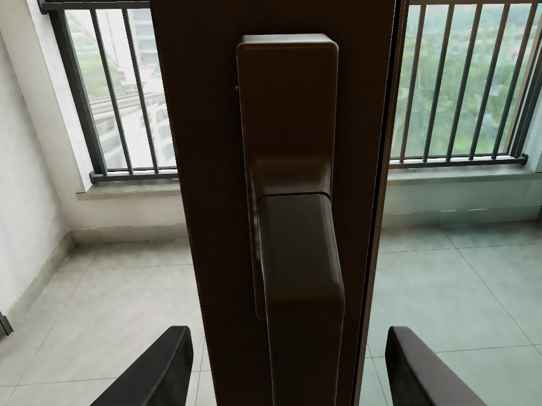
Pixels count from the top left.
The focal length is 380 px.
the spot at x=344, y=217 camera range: 0.16 metres
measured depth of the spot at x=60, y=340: 1.46 metres
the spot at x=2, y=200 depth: 1.50 metres
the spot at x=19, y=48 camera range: 1.57 metres
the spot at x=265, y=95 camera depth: 0.11 metres
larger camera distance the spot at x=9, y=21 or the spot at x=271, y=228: the spot at x=9, y=21
